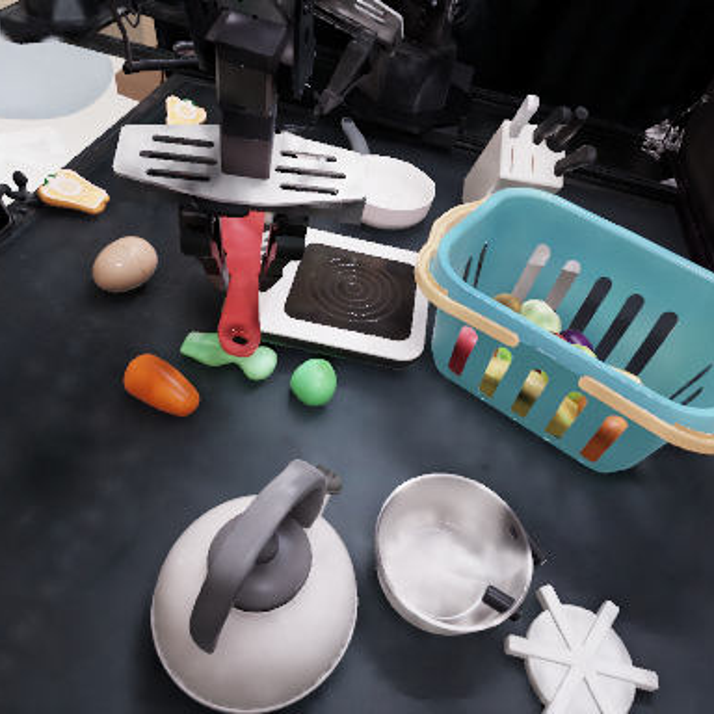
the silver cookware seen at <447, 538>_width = 10.4 cm
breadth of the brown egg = 5.7 cm
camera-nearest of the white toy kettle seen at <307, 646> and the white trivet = the white toy kettle
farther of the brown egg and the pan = the pan
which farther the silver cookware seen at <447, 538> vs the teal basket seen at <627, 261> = the teal basket
